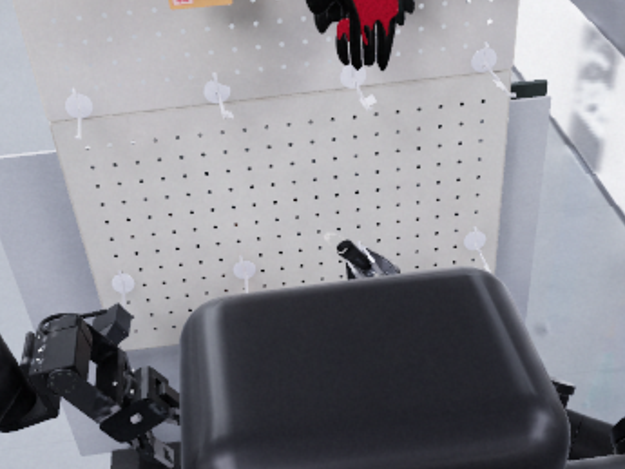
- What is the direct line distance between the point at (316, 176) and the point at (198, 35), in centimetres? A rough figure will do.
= 25
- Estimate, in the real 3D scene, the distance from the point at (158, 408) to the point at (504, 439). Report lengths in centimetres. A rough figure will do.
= 62
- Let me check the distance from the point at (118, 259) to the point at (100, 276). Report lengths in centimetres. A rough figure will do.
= 4
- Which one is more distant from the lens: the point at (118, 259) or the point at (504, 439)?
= point at (118, 259)
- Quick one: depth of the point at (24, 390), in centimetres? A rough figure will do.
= 101
